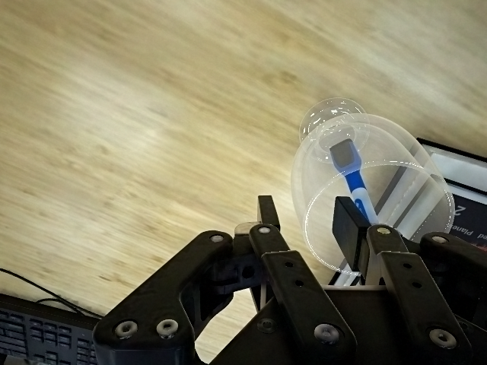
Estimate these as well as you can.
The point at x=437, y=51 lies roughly 7.3 inches from the fingertips.
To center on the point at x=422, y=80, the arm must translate right.
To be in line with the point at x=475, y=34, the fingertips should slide 5.6 inches right.
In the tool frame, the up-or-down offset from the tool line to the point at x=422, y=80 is 2.4 inches up.
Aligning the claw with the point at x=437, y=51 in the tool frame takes 4.7 inches right and 3.3 inches up.
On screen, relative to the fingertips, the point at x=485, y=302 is lower.
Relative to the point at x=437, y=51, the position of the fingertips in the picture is lower.
